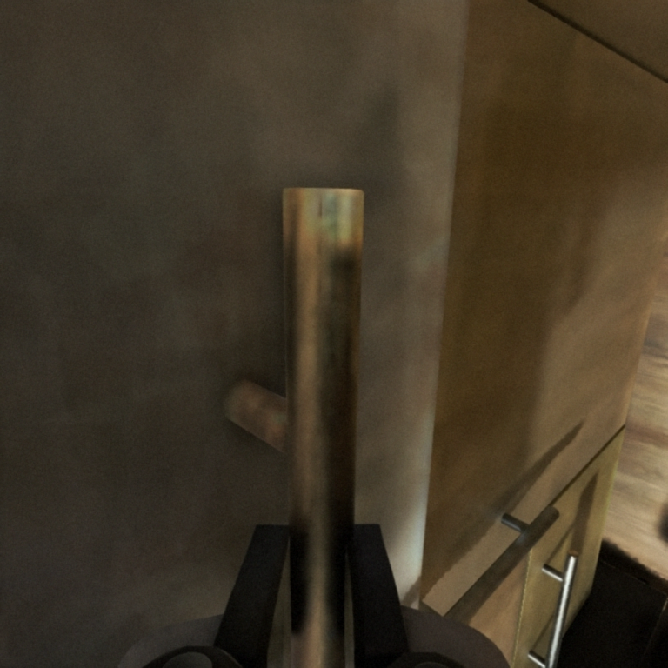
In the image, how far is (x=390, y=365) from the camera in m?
0.133

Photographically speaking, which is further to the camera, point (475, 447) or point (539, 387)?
point (539, 387)

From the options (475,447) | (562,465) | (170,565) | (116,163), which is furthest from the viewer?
(562,465)

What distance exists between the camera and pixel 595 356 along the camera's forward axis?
19.22 inches

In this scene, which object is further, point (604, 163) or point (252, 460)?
point (604, 163)

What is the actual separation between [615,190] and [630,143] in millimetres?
42

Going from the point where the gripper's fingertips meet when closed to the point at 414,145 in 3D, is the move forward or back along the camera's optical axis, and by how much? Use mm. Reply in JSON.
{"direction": "forward", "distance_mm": 27}

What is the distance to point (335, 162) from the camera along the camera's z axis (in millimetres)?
101

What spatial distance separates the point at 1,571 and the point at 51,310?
1.63 inches

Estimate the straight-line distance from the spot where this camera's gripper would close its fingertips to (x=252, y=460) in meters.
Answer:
0.027

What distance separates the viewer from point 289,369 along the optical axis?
2.90 inches

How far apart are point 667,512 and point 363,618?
91.4cm

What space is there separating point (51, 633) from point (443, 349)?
0.741ft

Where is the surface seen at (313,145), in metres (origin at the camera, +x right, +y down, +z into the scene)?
(-0.004, -0.039, 0.096)

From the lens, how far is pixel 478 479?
35.2 cm

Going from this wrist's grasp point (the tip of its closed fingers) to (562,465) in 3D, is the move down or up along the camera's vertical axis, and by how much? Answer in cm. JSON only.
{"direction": "down", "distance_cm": 9.3}

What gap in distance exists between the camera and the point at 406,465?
15.2 cm

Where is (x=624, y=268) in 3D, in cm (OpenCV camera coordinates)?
(30.1, -6.8, 48.7)

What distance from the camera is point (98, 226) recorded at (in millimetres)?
71

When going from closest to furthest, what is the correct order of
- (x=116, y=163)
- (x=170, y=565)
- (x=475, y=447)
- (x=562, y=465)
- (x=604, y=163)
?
1. (x=116, y=163)
2. (x=170, y=565)
3. (x=475, y=447)
4. (x=604, y=163)
5. (x=562, y=465)

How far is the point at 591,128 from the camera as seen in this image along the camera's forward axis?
0.346 m

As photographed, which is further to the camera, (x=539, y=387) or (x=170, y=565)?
(x=539, y=387)

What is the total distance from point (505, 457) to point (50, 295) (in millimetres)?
375

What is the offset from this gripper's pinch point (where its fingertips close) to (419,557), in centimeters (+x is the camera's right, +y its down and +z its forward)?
(3.4, 3.6, 8.2)

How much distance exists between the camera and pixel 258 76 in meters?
0.084

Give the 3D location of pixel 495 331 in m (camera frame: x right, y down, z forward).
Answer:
(0.108, -0.001, 0.314)

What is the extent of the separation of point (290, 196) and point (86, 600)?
79mm
